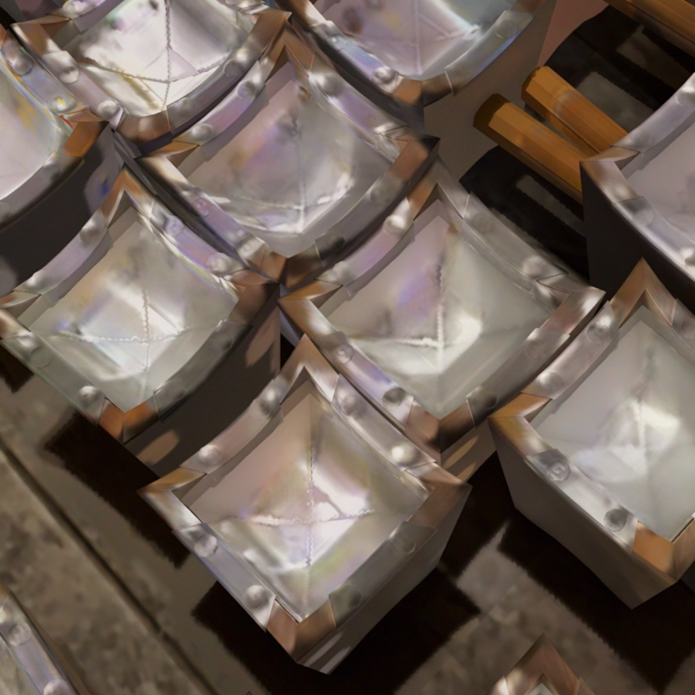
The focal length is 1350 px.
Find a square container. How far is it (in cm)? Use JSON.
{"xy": [308, 520], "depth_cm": 54.1}
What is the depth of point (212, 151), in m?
0.583
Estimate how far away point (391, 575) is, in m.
0.501
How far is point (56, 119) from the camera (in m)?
0.594
